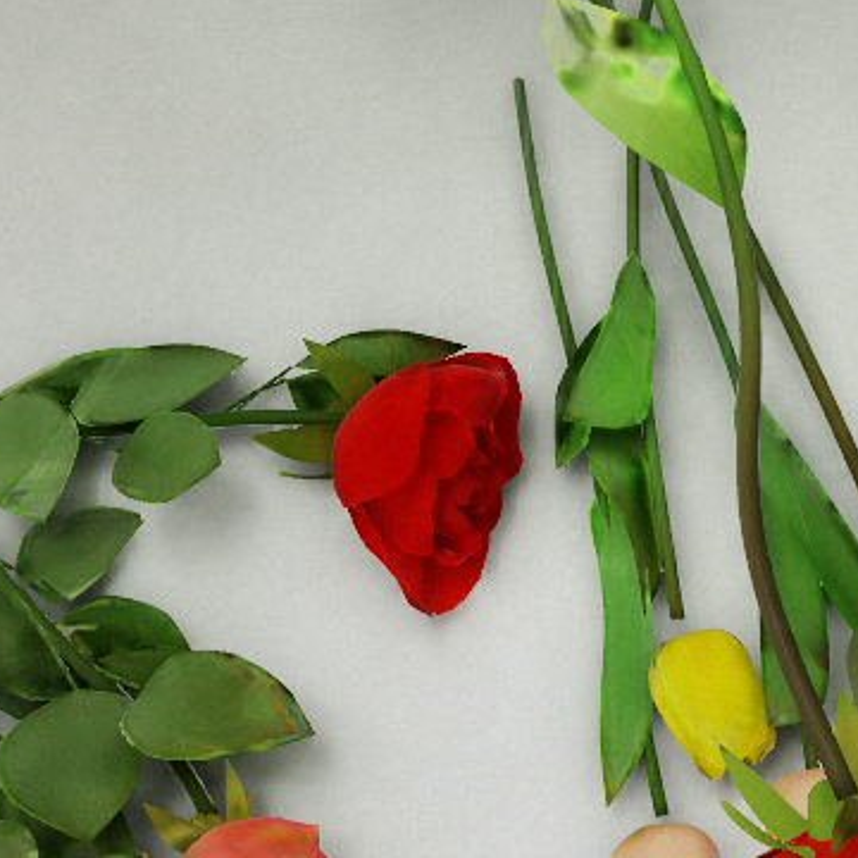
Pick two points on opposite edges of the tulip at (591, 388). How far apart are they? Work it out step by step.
True size ≈ 3.0 cm
Opposite edges: (557, 392), (652, 383)
Size in the image = √((652 - 557)² + (392 - 383)²) = 95 px
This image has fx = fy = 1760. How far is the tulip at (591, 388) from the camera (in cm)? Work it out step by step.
Distance from the camera = focal length × true size / size in the image = 1760 × 3.0 / 95 = 55.6 cm
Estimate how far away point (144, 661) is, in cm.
54.0
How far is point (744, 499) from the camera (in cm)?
37.4
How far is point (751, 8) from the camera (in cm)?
61.9
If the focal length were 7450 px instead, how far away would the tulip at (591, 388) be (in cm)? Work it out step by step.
Distance from the camera = focal length × true size / size in the image = 7450 × 3.0 / 95 = 235.3 cm
